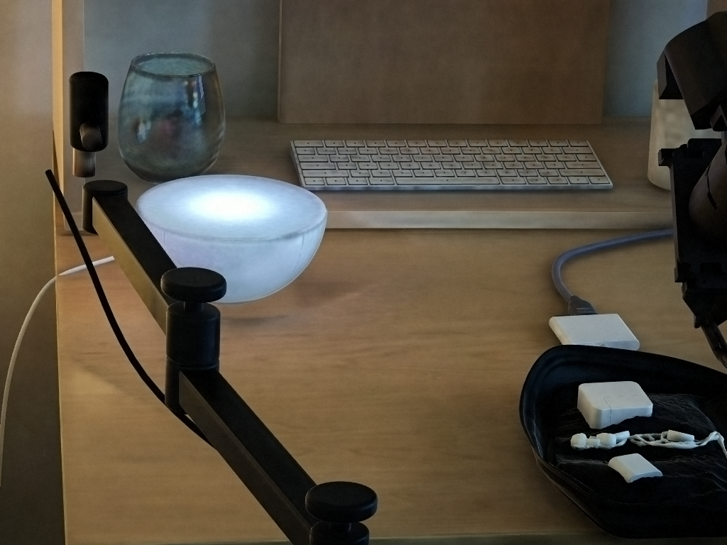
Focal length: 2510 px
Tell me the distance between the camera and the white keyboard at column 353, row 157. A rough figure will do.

Around 7 feet.

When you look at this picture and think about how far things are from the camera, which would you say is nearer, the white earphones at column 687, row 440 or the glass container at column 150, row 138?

The white earphones.

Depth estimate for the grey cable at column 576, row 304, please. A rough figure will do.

Around 6 feet.

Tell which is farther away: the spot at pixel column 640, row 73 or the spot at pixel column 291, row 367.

The spot at pixel column 640, row 73.

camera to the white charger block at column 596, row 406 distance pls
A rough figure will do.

Around 6 feet.

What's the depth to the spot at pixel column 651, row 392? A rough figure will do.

Around 6 feet.

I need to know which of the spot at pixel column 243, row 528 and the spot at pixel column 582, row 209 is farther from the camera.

The spot at pixel column 582, row 209.

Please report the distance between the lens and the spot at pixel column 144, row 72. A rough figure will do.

Around 7 feet.

